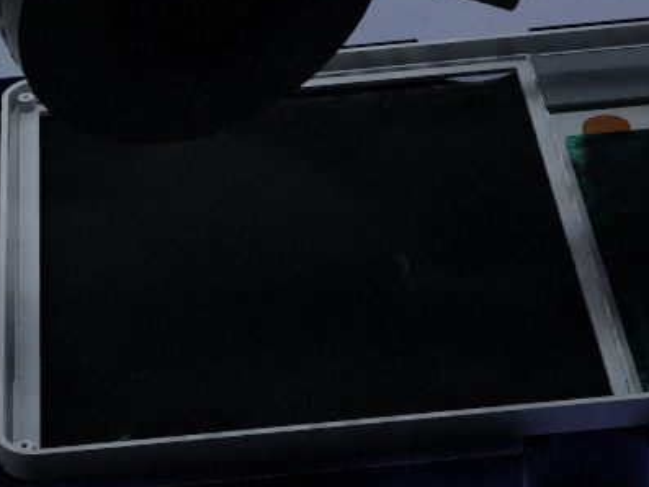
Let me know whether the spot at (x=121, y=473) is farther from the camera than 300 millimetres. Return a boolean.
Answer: True
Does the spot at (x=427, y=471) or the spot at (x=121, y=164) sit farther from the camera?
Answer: The spot at (x=121, y=164)
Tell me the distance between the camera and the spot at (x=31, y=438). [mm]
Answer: Around 631 millimetres
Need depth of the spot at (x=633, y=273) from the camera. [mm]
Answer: Around 669 millimetres
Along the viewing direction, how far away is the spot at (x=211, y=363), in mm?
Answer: Around 657 millimetres
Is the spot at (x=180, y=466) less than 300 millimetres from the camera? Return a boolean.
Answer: False
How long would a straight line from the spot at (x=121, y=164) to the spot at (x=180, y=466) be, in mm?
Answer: Around 136 millimetres
